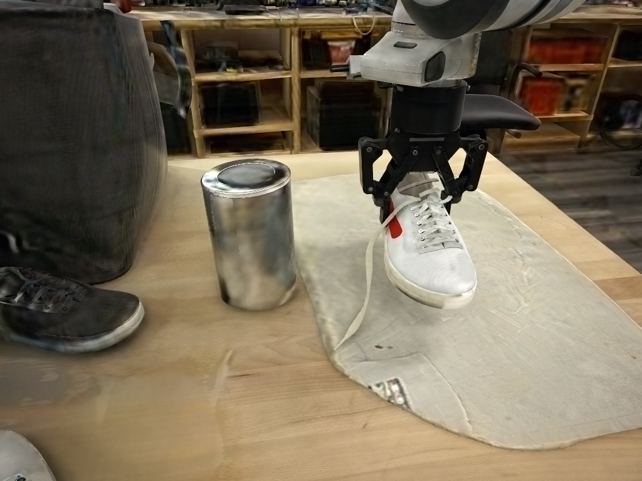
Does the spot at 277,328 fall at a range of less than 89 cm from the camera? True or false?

true

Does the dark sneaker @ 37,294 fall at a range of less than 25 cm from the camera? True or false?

false

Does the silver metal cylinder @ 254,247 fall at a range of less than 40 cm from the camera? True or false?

false

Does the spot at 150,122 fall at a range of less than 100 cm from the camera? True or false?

true

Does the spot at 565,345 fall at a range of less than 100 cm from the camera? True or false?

true

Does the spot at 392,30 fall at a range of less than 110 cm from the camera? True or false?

true

